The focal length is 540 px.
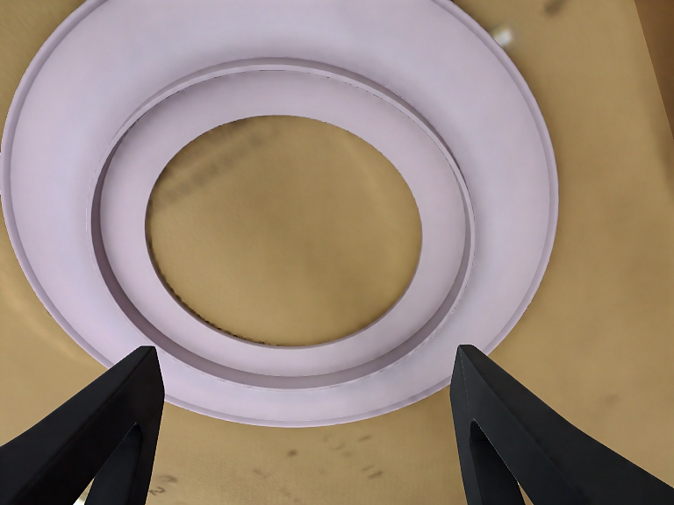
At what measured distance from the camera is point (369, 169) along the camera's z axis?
0.185 metres

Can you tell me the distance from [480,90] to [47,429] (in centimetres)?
14.7

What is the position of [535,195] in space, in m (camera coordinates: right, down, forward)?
(0.069, -0.020, 0.188)

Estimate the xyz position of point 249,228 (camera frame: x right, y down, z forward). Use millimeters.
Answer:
(-32, -9, 198)

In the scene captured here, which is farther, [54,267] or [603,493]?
[54,267]

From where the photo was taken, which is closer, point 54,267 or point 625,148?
point 625,148

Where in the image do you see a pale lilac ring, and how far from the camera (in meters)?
(492, 224), 0.194 meters

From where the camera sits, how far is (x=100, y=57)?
6.33 inches

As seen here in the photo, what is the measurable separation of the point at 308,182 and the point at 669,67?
0.119 metres

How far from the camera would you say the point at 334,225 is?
0.198 m

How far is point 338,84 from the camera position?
16.6 centimetres

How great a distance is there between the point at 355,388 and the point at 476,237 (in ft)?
0.296

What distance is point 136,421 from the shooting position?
9.4 centimetres

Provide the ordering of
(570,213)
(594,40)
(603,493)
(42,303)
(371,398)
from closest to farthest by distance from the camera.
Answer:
(603,493) < (594,40) < (570,213) < (42,303) < (371,398)

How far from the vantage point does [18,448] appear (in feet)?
0.225

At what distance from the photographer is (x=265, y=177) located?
18.7cm

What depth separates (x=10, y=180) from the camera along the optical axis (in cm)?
18.3

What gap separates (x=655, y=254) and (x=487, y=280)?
2.53 inches
